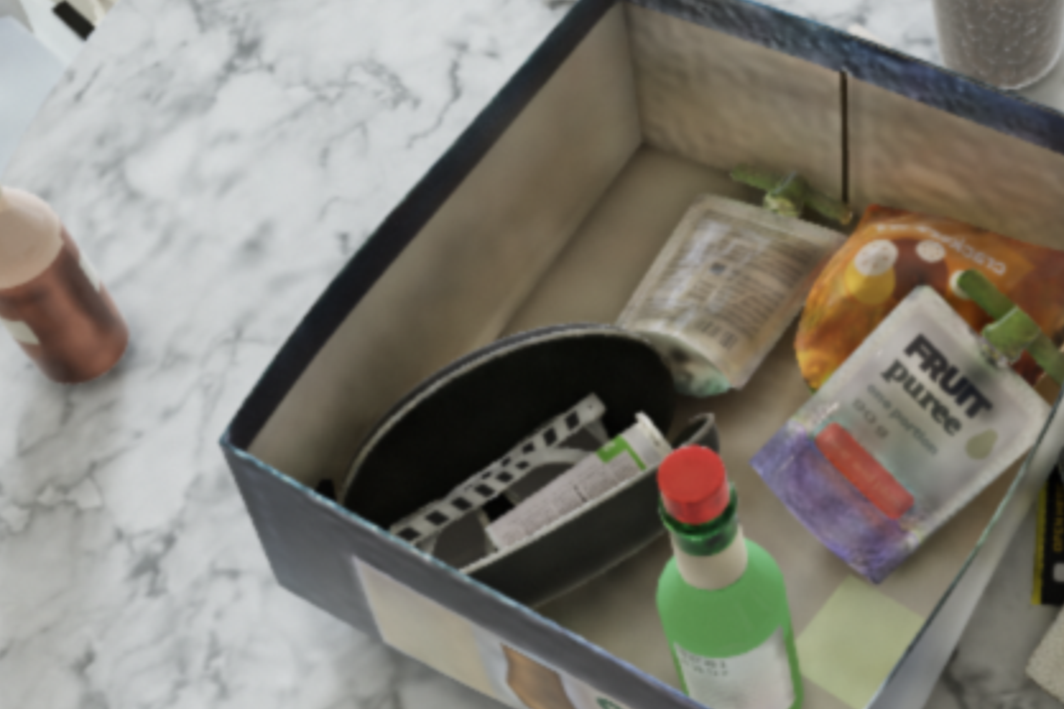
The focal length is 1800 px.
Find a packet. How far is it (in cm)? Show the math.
Location: (871, 455)
Opposite edges: (810, 530), (993, 347)
Size in pixels = √((993 − 810)² + (530 − 347)²) = 259 px
Actual size ≈ 10.7 cm
Distance from the camera = focal length × actual size / size in pixels = 1800 × 10.7 / 259 = 74.4 cm
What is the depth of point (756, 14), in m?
0.81
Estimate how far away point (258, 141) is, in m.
0.97
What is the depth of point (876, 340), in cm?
74.6
